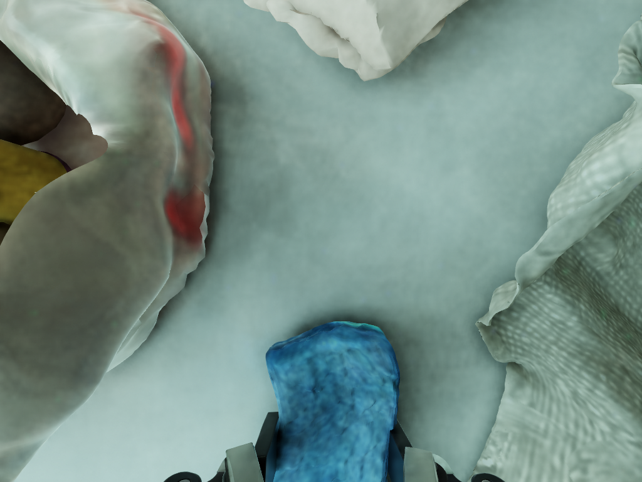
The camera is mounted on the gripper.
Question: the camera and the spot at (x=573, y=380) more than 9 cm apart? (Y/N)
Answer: Y

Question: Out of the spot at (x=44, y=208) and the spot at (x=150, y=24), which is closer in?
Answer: spot at (x=44, y=208)

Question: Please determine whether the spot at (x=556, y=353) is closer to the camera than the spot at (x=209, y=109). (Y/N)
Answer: Y

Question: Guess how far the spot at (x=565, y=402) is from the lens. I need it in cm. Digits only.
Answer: 13

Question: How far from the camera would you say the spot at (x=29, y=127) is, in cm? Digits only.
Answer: 14

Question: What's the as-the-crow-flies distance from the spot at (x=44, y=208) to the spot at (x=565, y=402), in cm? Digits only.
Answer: 23

